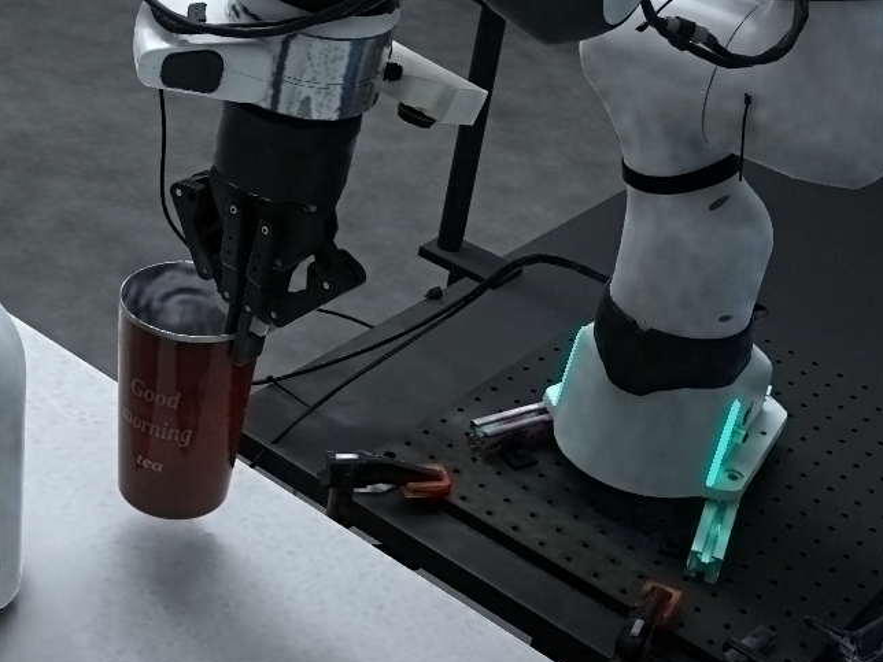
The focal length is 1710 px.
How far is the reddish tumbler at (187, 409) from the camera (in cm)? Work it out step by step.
Physical size ≈ 16.0 cm
Edge pixels: (187, 262), (187, 519)
Size in pixels = 519 − 262 = 257 px
Depth = focal length × physical size / size in pixels = 1710 × 16.0 / 257 = 106.5 cm
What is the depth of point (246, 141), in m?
0.889
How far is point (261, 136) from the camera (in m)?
0.880
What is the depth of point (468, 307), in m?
1.660
